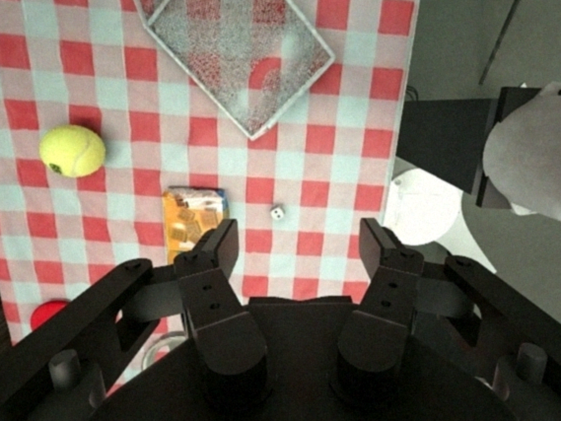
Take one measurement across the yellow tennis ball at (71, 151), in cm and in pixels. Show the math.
Physical span ≈ 6.5 cm
Edges: (71, 125), (71, 177)
Apparent span = 177 - 125 = 52 px
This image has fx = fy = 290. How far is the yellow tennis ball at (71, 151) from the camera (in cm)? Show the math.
Distance = focal length · physical span / apparent span = 290 · 6.5 / 52 = 36.2 cm
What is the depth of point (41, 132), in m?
0.40
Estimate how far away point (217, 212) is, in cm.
40.8
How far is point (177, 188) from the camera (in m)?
0.41
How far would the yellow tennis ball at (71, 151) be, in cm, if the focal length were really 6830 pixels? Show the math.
Distance = focal length · physical span / apparent span = 6830 · 6.5 / 52 = 853.8 cm
